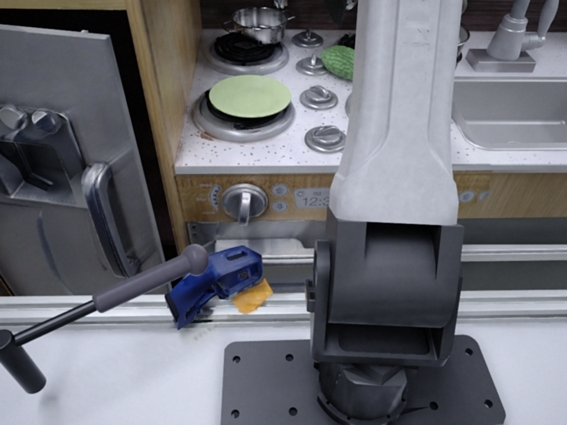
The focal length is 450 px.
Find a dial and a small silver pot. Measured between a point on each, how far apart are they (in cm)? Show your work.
Dial: at (330, 136), depth ≈ 51.8 cm
Small silver pot: at (269, 27), depth ≈ 63.6 cm
Difference across the image ≈ 19.0 cm
Depth difference = 63.6 - 51.8 = 11.8 cm
Straight-line distance = sqrt(difference across the image^2 + depth difference^2) = sqrt(19.0^2 + 11.8^2) = 22.4 cm
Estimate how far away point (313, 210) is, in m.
0.55
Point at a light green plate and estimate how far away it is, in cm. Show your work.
Pixel: (275, 95)
Opposite edges: (209, 96), (291, 96)
Size in pixels = 291 - 209 = 82 px
Real size ≈ 10.0 cm
Depth = focal length * real size / size in pixels = 450 * 10.0 / 82 = 54.9 cm
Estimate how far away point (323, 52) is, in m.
0.63
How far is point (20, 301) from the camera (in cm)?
34.7
